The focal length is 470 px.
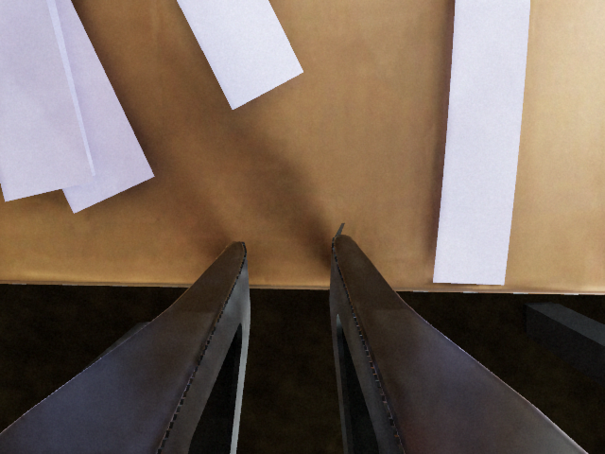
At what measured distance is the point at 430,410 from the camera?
4.9 centimetres

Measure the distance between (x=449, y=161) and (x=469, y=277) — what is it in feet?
0.092

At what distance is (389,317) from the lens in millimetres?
68

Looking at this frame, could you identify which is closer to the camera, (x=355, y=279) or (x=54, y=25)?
(x=355, y=279)

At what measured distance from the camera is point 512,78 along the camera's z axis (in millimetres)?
107

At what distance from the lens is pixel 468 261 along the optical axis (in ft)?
0.362

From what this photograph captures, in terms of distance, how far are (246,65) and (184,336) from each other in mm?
67

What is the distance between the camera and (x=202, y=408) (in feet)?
0.201

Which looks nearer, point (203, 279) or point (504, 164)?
point (203, 279)

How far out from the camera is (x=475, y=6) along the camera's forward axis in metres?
0.106

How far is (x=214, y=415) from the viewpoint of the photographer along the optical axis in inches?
3.50

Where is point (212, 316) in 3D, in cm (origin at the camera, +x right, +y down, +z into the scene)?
(-1.4, 1.3, 7.0)

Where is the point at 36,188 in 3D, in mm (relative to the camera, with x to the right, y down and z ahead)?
(-60, -9, 104)

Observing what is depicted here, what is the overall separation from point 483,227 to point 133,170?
3.25 inches

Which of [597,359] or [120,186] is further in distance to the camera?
[597,359]

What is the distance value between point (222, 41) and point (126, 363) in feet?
0.252

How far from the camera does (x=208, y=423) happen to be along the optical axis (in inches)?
3.47
